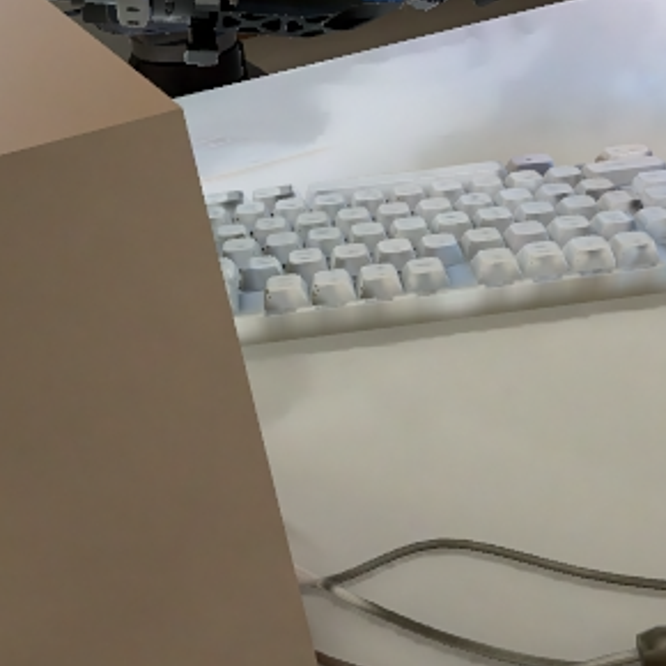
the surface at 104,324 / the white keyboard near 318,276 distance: 202mm.
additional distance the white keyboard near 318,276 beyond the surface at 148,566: 178mm.
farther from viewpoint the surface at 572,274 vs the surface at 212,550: The surface at 572,274.
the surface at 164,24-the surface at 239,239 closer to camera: The surface at 239,239.
